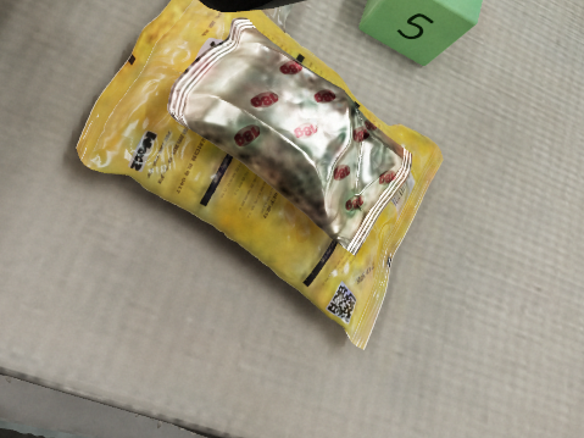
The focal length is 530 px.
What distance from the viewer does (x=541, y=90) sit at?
53.0 cm

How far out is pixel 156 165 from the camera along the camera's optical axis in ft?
1.091

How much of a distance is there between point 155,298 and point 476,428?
0.859 feet

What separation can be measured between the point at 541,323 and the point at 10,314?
1.346ft

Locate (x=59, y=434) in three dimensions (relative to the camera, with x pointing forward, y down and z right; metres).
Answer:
(0.814, 0.339, -0.367)

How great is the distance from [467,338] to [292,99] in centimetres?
24.3

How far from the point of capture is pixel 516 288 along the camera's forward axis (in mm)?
461

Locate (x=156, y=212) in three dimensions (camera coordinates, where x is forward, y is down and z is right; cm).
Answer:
(36.1, -0.4, -9.4)

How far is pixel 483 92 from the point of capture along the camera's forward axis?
501mm

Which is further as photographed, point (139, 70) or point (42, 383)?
point (139, 70)

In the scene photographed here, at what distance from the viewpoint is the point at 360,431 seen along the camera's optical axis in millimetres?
380

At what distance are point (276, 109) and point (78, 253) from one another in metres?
0.157

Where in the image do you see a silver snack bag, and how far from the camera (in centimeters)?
(323, 156), 32.2 centimeters

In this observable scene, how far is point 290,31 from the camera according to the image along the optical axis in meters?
0.438

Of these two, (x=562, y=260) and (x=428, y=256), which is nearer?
(x=428, y=256)

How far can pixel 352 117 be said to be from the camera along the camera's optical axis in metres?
0.336

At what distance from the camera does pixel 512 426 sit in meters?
0.428

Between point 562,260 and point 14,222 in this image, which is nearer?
point 14,222
